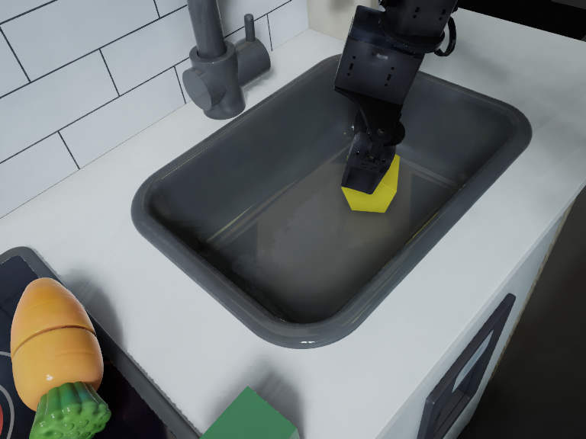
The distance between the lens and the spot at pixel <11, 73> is 29 cm.
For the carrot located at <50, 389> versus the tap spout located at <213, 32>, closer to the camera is the carrot.
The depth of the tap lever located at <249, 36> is 37 cm.
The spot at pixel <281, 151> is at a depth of 40 cm.
